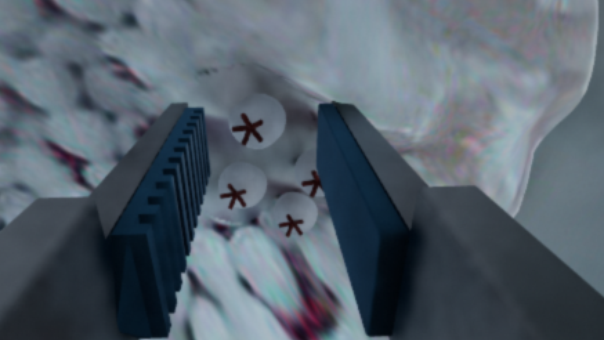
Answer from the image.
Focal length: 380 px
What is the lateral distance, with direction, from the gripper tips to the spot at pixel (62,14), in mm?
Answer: 45 mm left
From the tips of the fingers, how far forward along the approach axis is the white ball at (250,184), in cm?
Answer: Around 1.5 cm
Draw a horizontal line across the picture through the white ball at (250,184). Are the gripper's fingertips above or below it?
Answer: Above
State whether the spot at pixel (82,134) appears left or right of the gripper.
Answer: Left
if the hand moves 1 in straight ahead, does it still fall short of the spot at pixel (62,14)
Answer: No
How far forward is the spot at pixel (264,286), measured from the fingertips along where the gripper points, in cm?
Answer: Around 1.2 cm
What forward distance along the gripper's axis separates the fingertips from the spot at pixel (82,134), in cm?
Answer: Around 1.9 cm
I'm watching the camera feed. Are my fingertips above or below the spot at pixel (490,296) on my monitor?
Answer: Above
